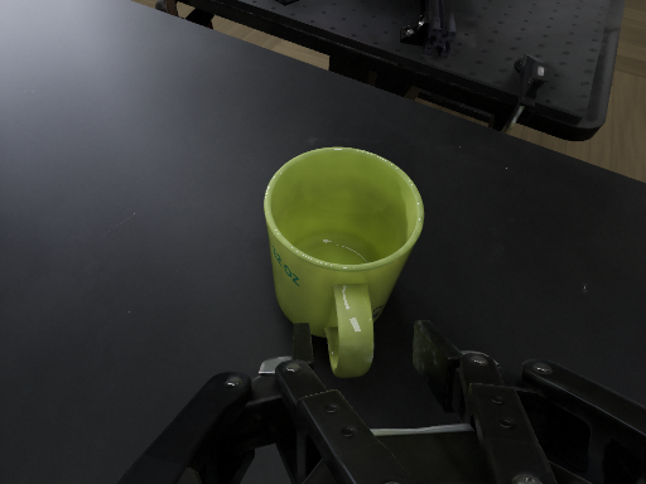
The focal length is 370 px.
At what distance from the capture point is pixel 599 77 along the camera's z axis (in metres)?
0.459

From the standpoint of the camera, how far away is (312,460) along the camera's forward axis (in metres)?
0.094

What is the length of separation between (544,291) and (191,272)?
10.60 inches

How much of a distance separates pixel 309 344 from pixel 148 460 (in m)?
0.070

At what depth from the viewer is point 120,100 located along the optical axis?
0.385 meters

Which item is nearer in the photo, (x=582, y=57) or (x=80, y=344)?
(x=80, y=344)

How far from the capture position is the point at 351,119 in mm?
389

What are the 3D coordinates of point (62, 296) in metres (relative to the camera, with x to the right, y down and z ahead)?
(-0.183, 0.038, 0.257)

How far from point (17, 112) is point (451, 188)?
43.0 cm

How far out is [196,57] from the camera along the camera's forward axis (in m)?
0.440

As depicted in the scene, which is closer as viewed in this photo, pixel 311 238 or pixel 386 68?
pixel 311 238

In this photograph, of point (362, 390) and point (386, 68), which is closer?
point (362, 390)

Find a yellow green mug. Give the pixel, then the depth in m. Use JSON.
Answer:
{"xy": [313, 231], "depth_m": 0.280}

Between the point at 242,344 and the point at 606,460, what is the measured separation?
0.645 ft

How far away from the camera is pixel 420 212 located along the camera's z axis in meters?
0.194

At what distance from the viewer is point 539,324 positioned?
0.266 m

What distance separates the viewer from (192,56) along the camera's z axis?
441 mm

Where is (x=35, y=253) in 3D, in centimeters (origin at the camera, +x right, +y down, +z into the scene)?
(-21.5, 0.9, 27.5)
